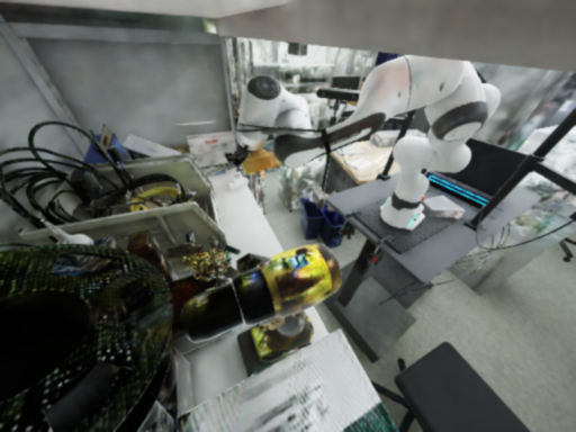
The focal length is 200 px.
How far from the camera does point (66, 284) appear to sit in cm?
17.8

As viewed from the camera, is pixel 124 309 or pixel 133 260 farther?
pixel 133 260

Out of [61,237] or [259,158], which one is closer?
[61,237]

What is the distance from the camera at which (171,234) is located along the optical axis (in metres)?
0.39

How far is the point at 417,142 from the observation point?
2.452ft

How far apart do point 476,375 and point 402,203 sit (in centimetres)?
100.5

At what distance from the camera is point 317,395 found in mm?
240

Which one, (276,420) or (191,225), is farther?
(191,225)

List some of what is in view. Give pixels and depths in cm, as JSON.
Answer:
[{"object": "gold tinsel", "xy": [179, 257], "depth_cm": 32.5}, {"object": "black cable", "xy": [116, 195], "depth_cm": 42.4}]

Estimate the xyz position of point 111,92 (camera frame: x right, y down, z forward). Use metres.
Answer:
(-0.477, -0.334, 0.546)

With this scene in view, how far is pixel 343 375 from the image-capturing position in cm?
25.5

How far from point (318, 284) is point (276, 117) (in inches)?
16.77

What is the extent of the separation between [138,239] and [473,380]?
1.58 metres

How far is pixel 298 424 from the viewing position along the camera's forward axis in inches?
8.72

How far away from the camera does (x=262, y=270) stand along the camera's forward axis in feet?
0.66

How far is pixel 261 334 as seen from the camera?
31.7 centimetres

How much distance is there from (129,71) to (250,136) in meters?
0.37

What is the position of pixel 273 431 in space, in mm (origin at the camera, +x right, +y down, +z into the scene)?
(-15, 232, 217)
